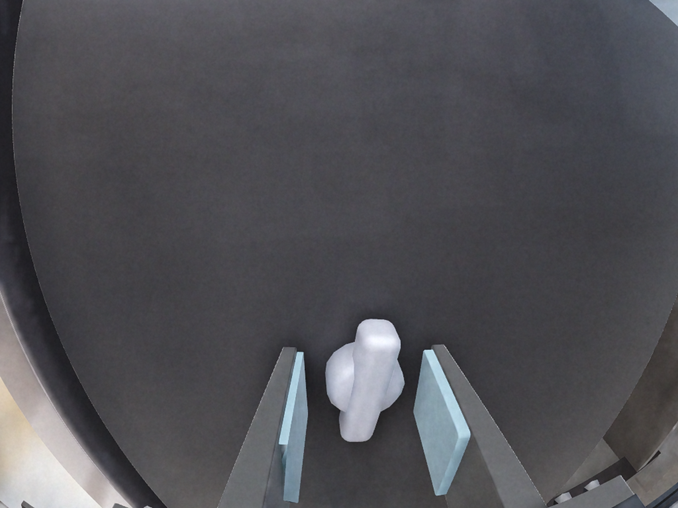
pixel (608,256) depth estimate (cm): 10.4
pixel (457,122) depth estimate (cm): 8.1
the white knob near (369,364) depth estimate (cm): 8.6
